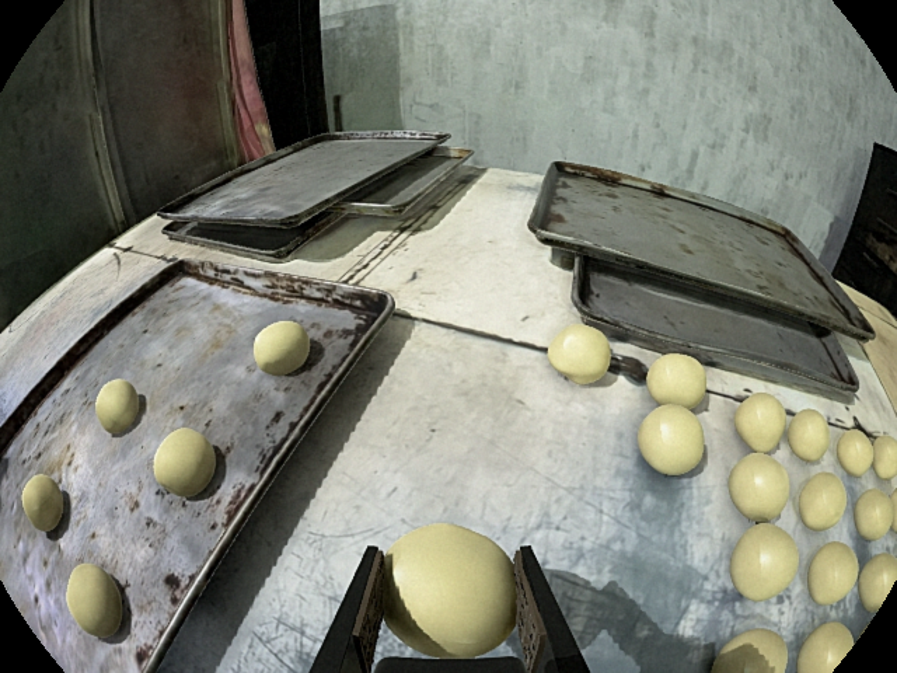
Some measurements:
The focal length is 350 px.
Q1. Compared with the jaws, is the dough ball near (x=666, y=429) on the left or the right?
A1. Right

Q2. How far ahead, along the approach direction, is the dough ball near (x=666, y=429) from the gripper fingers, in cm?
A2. 11.0 cm

